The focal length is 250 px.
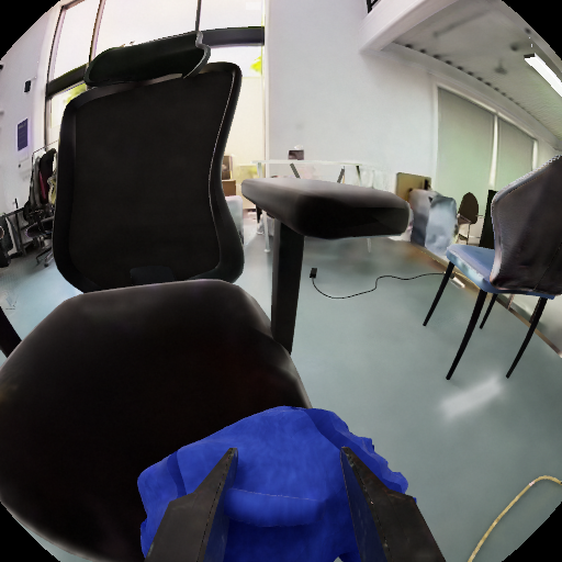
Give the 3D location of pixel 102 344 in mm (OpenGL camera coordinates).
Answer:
(-234, -83, -256)

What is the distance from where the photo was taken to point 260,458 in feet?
0.258

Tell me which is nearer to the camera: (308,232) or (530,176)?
(308,232)

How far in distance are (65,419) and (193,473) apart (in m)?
0.205

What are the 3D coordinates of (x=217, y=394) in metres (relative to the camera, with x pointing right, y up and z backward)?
(-0.060, -0.108, -0.213)

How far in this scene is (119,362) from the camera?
230mm

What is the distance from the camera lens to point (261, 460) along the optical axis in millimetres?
77

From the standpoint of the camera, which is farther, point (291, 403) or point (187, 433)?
point (291, 403)

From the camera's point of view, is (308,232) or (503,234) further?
(503,234)

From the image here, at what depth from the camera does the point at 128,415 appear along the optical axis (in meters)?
0.172

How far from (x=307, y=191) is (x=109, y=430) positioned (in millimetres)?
250

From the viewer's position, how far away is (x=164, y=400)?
195mm

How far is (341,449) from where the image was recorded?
73 mm

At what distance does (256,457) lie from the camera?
79 millimetres

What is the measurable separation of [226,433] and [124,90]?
799 mm

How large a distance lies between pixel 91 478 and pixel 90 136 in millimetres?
677

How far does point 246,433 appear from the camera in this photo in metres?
0.100

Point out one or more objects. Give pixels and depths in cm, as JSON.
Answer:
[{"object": "upholstered chair", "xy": [521, 271], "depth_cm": 43.7}]
